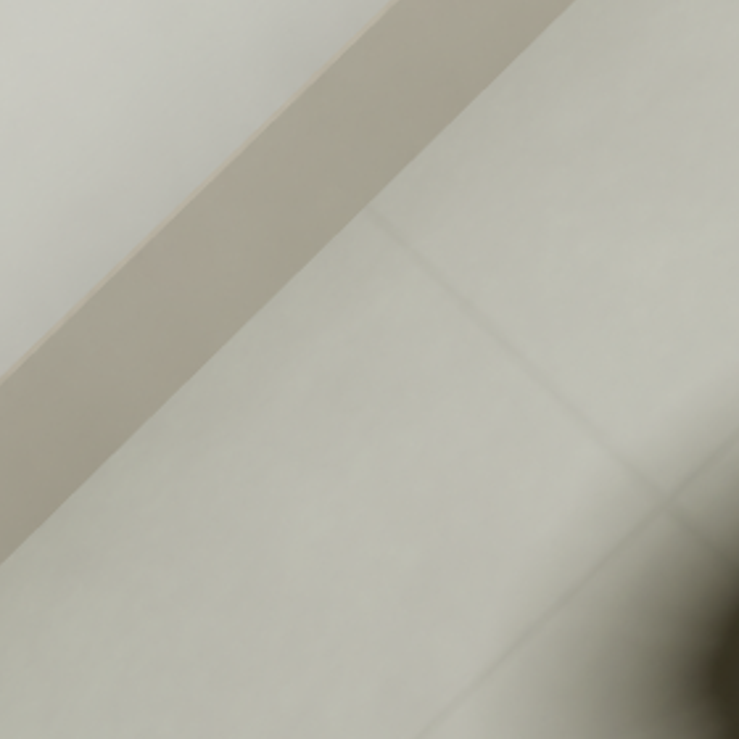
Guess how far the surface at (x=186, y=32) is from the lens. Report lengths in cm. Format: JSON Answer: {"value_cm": 113.2}
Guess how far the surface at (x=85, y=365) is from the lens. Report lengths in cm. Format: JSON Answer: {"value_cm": 119.9}
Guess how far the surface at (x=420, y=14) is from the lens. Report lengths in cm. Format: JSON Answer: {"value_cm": 118.9}
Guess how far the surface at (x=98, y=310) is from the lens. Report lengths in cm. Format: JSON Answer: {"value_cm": 118.5}
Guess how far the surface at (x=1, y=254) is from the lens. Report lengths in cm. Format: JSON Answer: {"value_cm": 114.7}
